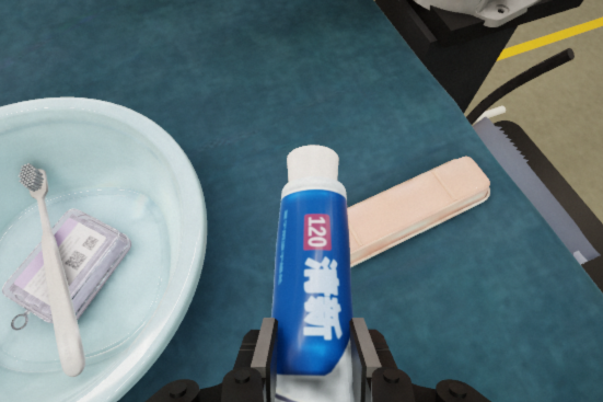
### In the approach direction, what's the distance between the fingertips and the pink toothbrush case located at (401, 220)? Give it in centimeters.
16.3

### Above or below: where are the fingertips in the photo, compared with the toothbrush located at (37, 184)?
Below

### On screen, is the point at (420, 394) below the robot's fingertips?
Yep

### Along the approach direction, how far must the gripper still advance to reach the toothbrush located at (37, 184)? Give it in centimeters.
16.3

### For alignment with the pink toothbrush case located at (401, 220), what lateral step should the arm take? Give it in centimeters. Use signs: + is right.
8.1

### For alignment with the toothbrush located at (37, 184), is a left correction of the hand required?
Yep

